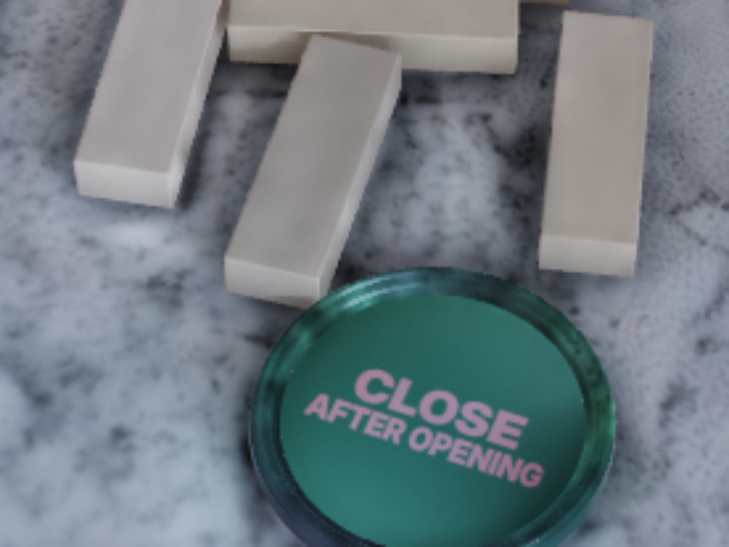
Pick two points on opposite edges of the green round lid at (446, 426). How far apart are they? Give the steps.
Physical size ≈ 8.6 cm
Endpoints: (248, 426), (614, 426)
Size in pixels = 614 - 248 = 366 px
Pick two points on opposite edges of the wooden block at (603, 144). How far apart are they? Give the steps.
Physical size ≈ 2.4 cm
Endpoints: (549, 139), (644, 148)
Size in pixels = √((644 - 549)² + (148 - 139)²) = 95 px
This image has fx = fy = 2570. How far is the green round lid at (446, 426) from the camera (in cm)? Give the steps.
Distance = focal length × physical size / size in pixels = 2570 × 8.6 / 366 = 60.4 cm
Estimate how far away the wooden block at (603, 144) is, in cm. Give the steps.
Distance = focal length × physical size / size in pixels = 2570 × 2.4 / 95 = 64.9 cm
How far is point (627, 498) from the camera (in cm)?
61.2
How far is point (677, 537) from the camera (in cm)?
60.7
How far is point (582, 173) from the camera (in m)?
0.649
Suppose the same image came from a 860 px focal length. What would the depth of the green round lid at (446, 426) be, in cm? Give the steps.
Distance = focal length × physical size / size in pixels = 860 × 8.6 / 366 = 20.2 cm
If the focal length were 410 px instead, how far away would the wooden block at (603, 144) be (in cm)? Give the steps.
Distance = focal length × physical size / size in pixels = 410 × 2.4 / 95 = 10.4 cm
